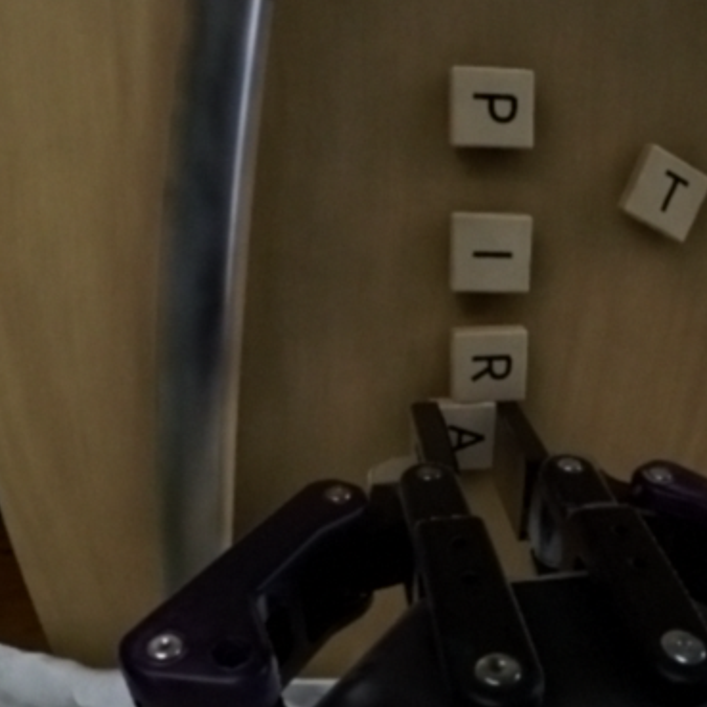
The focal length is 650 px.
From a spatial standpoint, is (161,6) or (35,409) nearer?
(161,6)

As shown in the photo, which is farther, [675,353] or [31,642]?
[31,642]

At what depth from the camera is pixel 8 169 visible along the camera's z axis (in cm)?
15.0

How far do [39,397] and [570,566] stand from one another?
0.145 m

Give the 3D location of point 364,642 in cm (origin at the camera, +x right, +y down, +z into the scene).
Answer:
(0.4, 9.5, 20.0)

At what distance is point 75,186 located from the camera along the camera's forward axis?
152mm

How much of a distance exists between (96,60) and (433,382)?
0.119 metres

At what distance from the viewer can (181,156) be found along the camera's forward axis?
122mm

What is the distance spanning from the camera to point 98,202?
154mm

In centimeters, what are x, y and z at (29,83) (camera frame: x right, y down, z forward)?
(-8.1, -7.1, 14.3)

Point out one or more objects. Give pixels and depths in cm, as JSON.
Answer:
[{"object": "letter tile", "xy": [476, 119], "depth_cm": 14.2}, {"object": "spatula", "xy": [223, 68], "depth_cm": 11.5}]

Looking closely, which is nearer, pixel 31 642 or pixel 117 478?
pixel 117 478

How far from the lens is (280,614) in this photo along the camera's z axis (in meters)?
0.105

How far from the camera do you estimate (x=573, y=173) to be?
15.2 cm

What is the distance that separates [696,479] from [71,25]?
17.6 centimetres

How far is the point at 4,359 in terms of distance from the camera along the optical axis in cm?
16.6

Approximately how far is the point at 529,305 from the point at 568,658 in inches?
3.99

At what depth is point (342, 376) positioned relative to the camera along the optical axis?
0.557 ft
